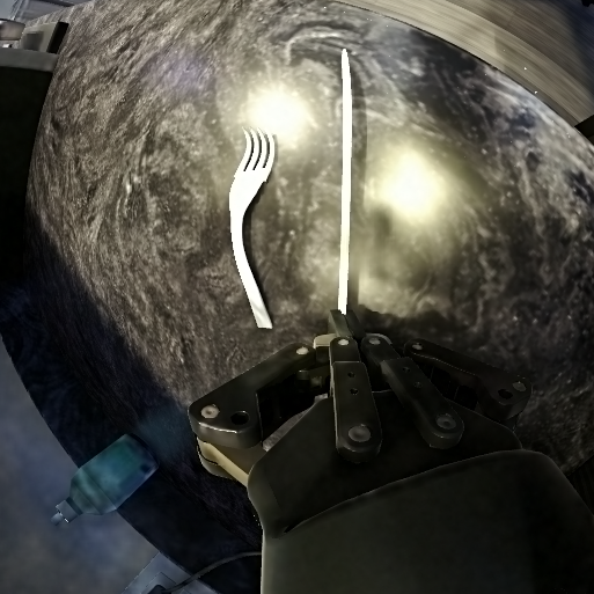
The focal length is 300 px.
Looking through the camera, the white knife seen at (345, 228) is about 5.7 inches away.
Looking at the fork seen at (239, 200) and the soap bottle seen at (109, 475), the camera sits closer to the fork.
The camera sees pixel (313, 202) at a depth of 7.1 inches.
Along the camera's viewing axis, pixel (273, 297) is 8.2 inches out.
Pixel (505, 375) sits 3.6 inches from the camera.
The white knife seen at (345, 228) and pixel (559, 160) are 5.5 inches apart.
